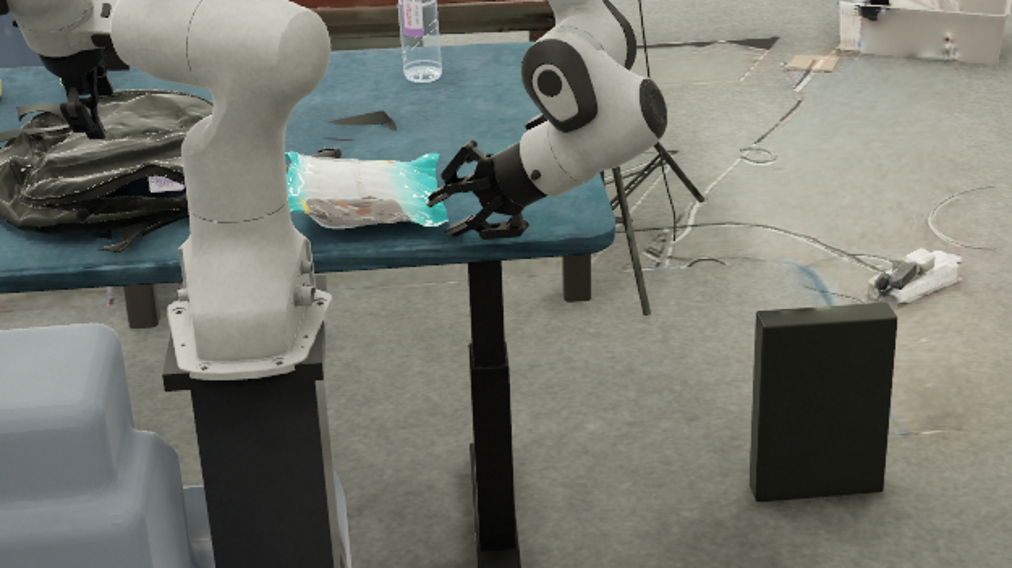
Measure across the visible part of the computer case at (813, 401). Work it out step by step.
Physical size ≈ 23.6 cm
Edges: (753, 399), (890, 404)
Size in the image = sqrt((890 - 753)^2 + (404 - 399)^2) = 137 px
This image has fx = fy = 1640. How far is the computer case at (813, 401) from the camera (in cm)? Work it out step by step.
Distance from the camera = focal length * physical size / size in the image = 1640 * 23.6 / 137 = 282.5 cm
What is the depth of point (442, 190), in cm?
207.2
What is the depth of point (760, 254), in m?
3.709
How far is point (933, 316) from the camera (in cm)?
345.7
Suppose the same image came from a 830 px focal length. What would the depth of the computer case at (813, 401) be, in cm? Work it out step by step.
Distance from the camera = focal length * physical size / size in the image = 830 * 23.6 / 137 = 143.0 cm
